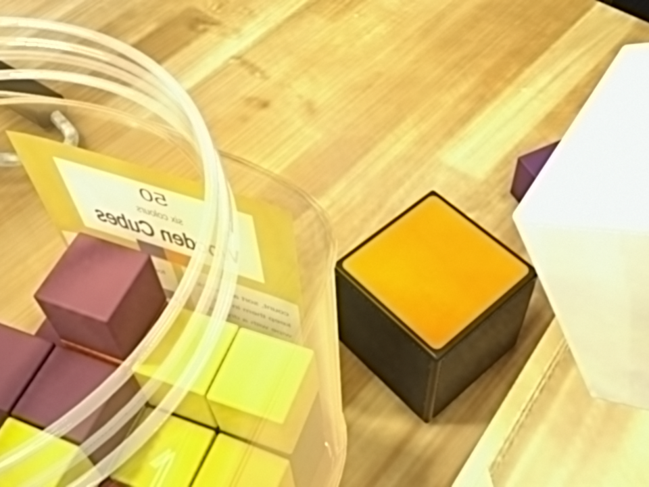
Query: At what distance from the camera does the spot at (253, 2) appear? Round it.
Result: Looks like 47 cm.
Query: Quick one: depth of the plum block @ (93, 313)? Round it.
Result: 22 cm, roughly.
Query: Do you think the spot at (461, 142) or the spot at (645, 446) is closer to the camera?
Result: The spot at (645, 446) is the nearer one.
Query: Give the depth of the spot at (384, 269) relative to the camera. Round it.
Result: Around 28 cm.
Query: depth of the spot at (525, 403)
Round it.
Result: About 25 cm from the camera.
